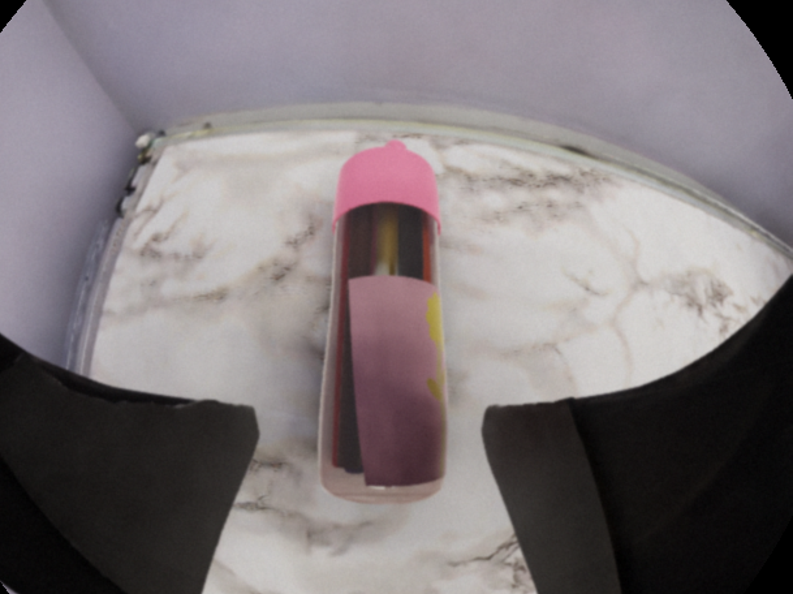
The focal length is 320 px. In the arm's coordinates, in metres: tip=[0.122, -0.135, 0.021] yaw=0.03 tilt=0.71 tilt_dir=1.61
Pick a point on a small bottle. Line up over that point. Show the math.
Small bottle: at (383, 253)
Spot straight below the gripper: (371, 404)
Gap right in the image ≈ 0.004 m
Gap up in the image ≈ 0.046 m
Image right, in the arm's axes = (cos(yaw), sin(yaw)) = (cos(0.03), sin(0.03)) = (1.000, 0.030)
Image up, in the arm's axes = (-sin(yaw), cos(yaw)) = (-0.030, 1.000)
Move = gap right × image right + gap up × image up = 0.004 × (1.000, 0.030) + 0.046 × (-0.030, 1.000) = (0.003, 0.046) m
Target = tip + move = (0.122, -0.135) + (0.003, 0.046) = (0.125, -0.089) m
Length of the move = √(0.003² + 0.046²) = 0.046 m
Lined up already (within 0.02 m)? 0.046 ≥ 0.02, so no
